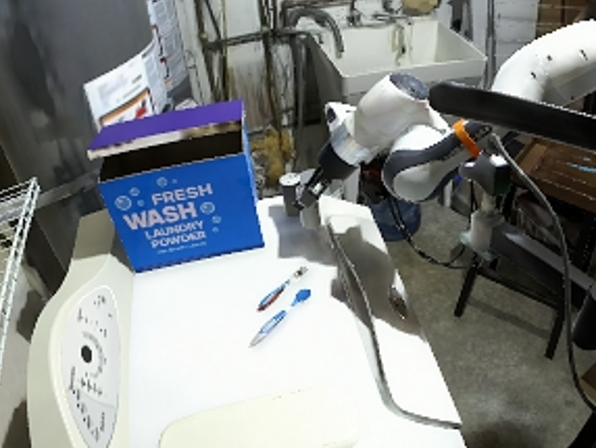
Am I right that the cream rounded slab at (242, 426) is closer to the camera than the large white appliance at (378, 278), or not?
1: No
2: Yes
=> 2
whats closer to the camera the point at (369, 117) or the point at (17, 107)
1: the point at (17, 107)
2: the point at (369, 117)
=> 2
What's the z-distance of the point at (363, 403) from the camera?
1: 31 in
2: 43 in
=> 1
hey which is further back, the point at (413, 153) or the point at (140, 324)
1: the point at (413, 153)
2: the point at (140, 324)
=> 2
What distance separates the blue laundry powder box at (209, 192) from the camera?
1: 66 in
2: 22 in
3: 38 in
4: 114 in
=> 3
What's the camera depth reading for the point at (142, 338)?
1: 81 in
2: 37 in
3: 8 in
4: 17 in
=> 2
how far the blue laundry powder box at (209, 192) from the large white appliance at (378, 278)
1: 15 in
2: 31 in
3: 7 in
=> 1
